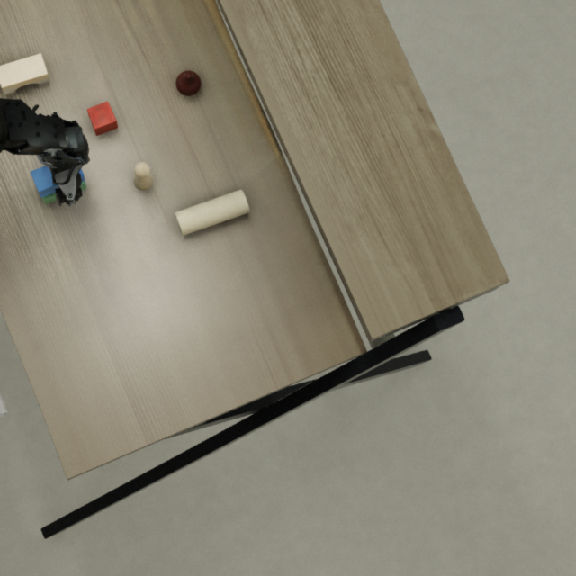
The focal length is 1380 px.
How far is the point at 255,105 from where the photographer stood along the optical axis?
1774mm

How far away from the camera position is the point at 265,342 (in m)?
1.72

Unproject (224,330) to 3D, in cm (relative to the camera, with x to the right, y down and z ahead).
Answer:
(-7.9, 5.3, 171.7)

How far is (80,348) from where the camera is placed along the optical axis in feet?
5.58

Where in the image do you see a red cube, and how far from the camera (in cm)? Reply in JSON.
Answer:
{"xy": [98, 113], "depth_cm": 172.8}

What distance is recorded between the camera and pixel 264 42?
165.1 centimetres

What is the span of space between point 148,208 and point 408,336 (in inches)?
14.50

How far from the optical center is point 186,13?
1.79 m

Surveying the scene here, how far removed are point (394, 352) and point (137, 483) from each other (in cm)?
62.5

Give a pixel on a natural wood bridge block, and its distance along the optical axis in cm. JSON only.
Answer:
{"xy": [24, 71], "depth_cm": 173.2}

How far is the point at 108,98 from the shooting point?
5.783 ft

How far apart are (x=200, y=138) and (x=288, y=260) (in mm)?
195

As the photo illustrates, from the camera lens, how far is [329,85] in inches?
64.82

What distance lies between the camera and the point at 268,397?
6.260 feet

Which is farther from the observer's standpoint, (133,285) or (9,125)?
(133,285)

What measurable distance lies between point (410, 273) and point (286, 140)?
0.704 feet

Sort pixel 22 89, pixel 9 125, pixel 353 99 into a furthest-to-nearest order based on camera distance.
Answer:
pixel 22 89 → pixel 353 99 → pixel 9 125

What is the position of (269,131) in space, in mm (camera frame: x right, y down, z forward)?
(-24, -201, 1769)

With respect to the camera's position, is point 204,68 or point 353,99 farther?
point 204,68

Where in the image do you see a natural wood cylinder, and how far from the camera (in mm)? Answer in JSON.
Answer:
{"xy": [211, 213], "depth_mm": 1713}
